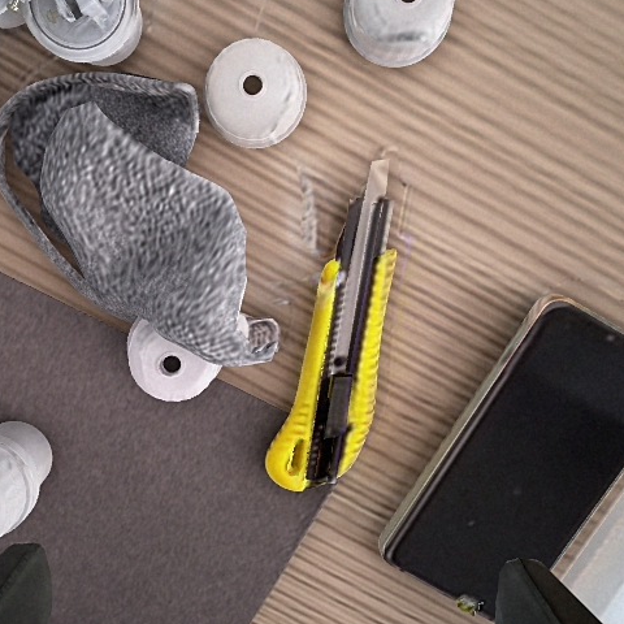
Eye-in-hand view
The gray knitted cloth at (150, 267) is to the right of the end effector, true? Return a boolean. False
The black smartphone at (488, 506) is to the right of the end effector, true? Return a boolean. True
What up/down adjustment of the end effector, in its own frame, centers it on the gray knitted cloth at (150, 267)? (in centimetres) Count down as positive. 3.8
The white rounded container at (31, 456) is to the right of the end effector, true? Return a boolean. False
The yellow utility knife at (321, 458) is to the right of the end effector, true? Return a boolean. True
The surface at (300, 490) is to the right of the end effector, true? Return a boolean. True
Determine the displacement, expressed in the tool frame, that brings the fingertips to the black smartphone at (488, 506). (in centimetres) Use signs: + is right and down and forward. (11.1, 15.7, 16.5)
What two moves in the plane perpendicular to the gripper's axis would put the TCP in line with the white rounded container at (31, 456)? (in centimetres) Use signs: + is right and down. (-11.8, 13.3)
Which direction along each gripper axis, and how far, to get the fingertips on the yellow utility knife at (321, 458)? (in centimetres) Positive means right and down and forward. (2.7, 13.6, 17.2)
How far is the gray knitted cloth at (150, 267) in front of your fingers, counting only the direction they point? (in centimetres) 18.7
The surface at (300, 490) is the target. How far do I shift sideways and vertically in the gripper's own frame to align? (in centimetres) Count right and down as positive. (1.7, 15.2)
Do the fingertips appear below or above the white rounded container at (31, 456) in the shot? Below
